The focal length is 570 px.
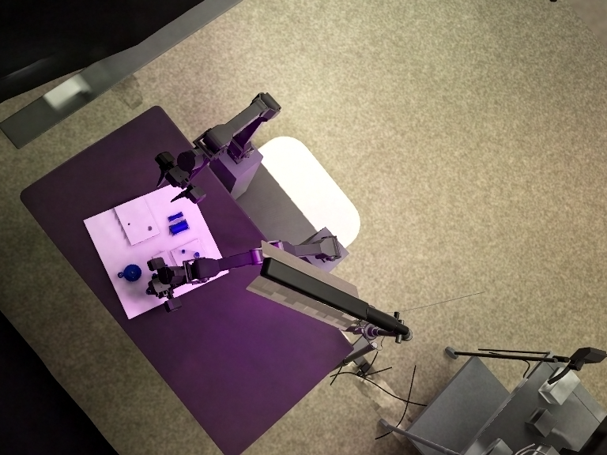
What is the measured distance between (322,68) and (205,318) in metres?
1.802

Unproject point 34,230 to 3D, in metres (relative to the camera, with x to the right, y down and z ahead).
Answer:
(-1.307, 0.013, 2.762)

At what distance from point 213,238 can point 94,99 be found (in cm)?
132.6

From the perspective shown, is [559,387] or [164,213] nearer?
[164,213]

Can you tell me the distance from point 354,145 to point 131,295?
1671 mm

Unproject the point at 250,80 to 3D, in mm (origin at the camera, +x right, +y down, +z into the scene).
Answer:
(-295, -811, 3148)

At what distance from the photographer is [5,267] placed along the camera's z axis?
2.704 m

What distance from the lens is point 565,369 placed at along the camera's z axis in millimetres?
2231

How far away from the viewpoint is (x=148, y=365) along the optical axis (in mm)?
2769

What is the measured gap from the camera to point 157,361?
6.481 ft

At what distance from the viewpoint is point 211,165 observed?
2.306 meters

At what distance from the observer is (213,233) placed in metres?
2.097

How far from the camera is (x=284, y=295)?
4.773 ft

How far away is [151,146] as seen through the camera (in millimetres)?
2104

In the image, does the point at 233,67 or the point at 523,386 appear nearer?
the point at 523,386

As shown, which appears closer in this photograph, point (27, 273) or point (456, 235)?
point (27, 273)

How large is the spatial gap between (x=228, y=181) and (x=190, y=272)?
0.558m

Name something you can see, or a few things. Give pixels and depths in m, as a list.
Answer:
- black bar light [292, 267]: 1.473 m
